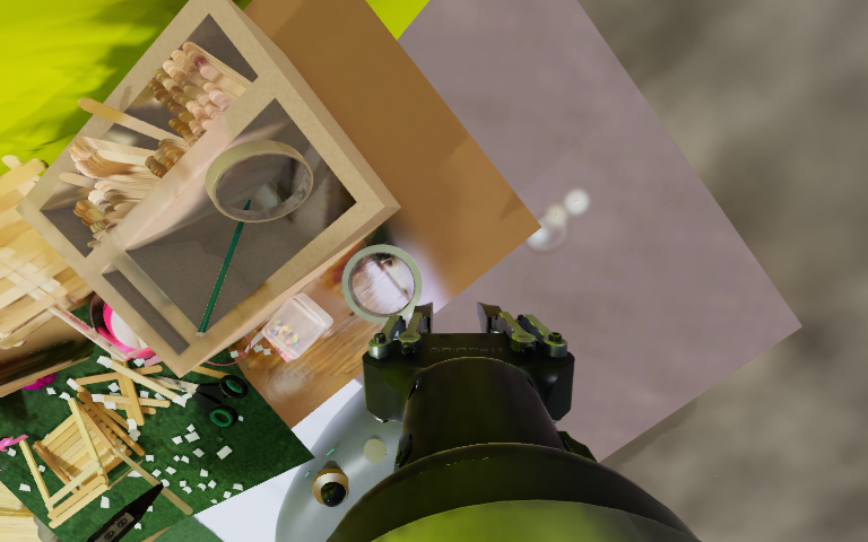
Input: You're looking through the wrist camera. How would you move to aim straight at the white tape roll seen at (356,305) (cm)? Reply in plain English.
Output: 11.4 cm left and 2.7 cm down.
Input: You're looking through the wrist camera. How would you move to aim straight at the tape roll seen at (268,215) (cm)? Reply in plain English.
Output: 19.7 cm left and 7.9 cm up.
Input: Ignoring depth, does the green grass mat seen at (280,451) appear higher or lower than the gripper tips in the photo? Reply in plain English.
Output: The green grass mat seen at (280,451) is lower in the photo.
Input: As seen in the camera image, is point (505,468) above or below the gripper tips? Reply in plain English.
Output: Point (505,468) appears below the gripper tips in the camera image.
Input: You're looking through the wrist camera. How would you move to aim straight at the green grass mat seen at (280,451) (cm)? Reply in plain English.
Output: 23.2 cm left and 23.9 cm down.
